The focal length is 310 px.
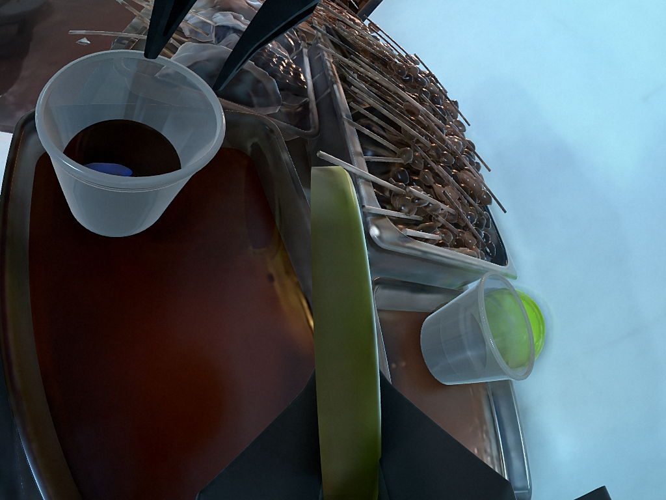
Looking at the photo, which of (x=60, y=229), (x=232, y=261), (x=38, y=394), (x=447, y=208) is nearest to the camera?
(x=38, y=394)

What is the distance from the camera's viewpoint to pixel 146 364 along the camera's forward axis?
0.600ft

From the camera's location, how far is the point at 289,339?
26.2 cm

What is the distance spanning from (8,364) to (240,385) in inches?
6.59

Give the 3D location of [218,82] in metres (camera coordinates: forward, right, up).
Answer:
(0.146, -0.062, 0.090)

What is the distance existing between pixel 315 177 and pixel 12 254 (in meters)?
0.218

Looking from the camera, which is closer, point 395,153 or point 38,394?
point 38,394

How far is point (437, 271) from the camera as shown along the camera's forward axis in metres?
0.371

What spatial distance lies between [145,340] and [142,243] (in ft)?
0.257

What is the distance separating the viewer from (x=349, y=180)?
7.4 cm

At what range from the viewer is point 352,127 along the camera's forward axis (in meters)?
0.321

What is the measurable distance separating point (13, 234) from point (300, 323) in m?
0.249

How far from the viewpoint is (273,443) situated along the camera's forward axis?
5.1cm

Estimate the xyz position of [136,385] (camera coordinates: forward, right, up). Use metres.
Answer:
(0.172, -0.133, -0.092)

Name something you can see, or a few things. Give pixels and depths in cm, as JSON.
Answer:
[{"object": "skewered food", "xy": [417, 78], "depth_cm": 43.2}, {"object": "clear plastic cup", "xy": [481, 314], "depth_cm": 28.7}]

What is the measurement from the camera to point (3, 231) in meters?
0.126

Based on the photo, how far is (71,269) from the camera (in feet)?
0.576

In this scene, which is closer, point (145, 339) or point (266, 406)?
point (145, 339)
